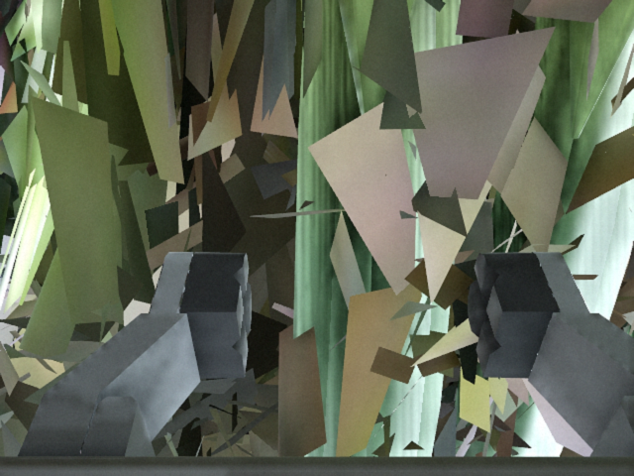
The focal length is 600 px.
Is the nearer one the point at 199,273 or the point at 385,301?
the point at 199,273

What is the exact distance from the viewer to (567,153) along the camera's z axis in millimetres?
159

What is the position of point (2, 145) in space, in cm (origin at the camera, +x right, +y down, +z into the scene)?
(-10.6, -3.1, 20.0)

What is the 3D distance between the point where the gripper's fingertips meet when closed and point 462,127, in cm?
3.5

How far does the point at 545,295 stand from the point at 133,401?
2.67 inches

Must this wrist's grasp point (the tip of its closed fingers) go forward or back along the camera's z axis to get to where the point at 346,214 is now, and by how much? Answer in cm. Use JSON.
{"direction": "forward", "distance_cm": 3.4}

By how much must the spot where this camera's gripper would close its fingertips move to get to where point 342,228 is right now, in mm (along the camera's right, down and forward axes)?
(-3, -9, 22)

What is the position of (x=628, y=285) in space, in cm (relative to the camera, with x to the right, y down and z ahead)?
(10.2, 1.5, 19.5)

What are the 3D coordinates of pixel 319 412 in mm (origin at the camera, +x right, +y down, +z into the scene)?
(1, 42, 142)

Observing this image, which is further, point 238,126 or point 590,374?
point 238,126

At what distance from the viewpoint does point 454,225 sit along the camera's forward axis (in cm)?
12.3

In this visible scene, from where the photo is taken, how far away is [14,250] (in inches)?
6.92

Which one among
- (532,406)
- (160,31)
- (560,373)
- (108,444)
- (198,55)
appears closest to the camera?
(108,444)

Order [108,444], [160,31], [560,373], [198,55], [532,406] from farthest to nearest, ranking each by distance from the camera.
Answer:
[532,406]
[198,55]
[160,31]
[560,373]
[108,444]

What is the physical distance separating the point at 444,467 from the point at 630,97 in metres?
0.120

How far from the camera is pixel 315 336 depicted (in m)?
0.166

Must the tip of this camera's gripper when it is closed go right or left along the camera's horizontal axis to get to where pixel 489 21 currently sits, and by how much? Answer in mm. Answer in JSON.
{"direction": "right", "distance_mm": 24}

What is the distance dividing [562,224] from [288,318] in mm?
103

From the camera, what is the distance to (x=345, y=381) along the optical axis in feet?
0.464

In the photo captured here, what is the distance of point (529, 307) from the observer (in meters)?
0.099

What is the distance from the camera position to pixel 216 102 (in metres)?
0.132

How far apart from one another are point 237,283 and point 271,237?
0.103 meters

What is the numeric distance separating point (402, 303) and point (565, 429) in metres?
0.050

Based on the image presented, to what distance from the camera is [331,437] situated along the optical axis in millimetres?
182

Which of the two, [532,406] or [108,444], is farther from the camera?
[532,406]

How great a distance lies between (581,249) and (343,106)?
8.5cm

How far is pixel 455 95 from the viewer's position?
0.115 m
